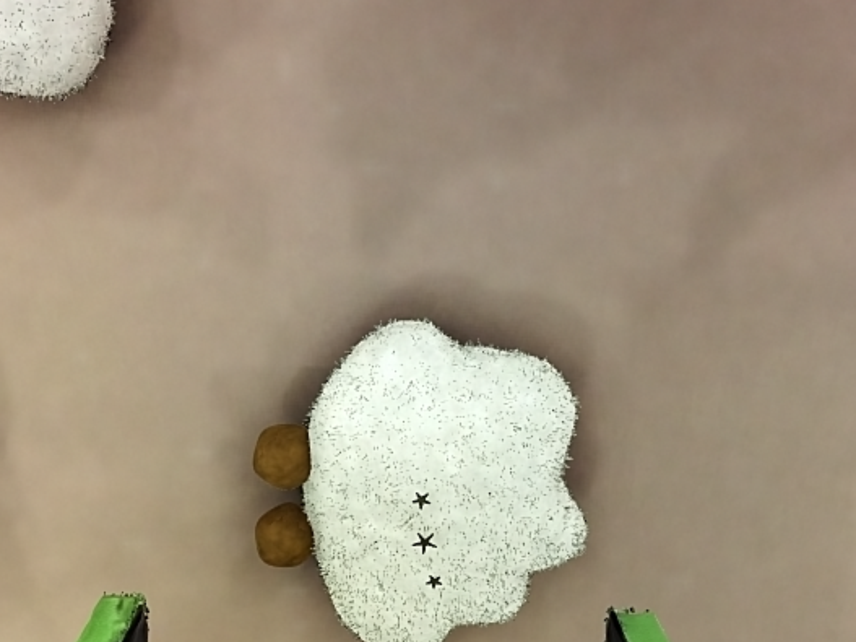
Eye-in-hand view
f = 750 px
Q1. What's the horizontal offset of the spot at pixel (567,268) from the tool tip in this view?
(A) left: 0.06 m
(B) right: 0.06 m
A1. (B) right: 0.06 m

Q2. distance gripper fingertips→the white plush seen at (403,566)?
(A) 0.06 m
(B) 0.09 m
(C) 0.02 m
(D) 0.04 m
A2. (A) 0.06 m

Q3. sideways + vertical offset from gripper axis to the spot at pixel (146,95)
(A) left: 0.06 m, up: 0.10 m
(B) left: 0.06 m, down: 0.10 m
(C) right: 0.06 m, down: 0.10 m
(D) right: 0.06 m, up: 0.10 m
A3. (A) left: 0.06 m, up: 0.10 m

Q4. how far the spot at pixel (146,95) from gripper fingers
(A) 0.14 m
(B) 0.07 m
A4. (A) 0.14 m

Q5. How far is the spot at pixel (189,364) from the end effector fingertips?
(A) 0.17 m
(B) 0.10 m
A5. (B) 0.10 m

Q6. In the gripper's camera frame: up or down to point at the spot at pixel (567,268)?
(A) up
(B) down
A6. (A) up

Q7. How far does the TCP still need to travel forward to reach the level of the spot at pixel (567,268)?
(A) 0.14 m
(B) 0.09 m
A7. (B) 0.09 m

